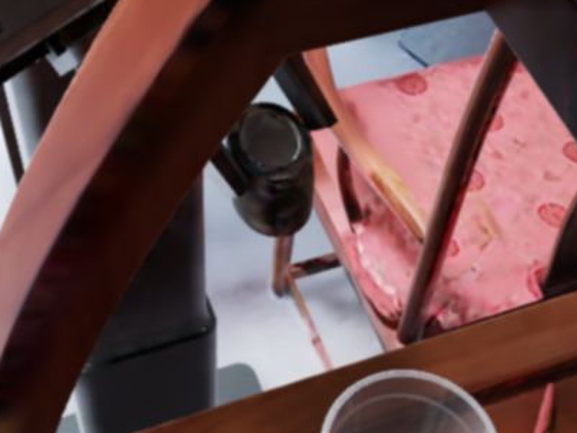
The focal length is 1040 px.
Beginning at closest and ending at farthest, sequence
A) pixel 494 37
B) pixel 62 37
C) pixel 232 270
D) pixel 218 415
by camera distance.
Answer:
pixel 62 37 → pixel 218 415 → pixel 494 37 → pixel 232 270

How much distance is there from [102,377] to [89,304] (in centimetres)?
83.2

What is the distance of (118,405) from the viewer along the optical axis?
113.8 cm

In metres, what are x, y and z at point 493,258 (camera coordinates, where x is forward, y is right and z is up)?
(1.422, 0.282, -0.058)

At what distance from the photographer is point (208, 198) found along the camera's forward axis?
83.63 inches

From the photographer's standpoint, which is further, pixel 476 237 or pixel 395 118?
pixel 395 118

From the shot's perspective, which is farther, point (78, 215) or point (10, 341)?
point (10, 341)

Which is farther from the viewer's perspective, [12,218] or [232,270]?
[232,270]

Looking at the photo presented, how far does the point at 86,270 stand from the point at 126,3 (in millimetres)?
69

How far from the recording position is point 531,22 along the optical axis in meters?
0.219

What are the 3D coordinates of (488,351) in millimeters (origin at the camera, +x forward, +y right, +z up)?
(432, 84, -57)

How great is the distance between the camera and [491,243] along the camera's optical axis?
143.7 cm

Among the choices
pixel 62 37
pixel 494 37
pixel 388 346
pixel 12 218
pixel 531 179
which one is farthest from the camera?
pixel 531 179

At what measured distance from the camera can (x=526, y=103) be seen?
160.1 centimetres

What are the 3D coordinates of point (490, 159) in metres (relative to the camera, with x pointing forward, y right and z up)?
(1.528, 0.299, 0.084)

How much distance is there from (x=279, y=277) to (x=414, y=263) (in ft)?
1.786

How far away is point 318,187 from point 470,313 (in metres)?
0.303

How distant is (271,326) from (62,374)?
5.454 feet

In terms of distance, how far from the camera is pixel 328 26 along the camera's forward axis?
8.81 inches

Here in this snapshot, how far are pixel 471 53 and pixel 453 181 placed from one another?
120.0 cm

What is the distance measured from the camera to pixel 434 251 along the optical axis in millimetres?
1202

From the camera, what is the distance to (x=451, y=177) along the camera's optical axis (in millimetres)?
1098

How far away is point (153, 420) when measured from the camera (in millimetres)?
1199
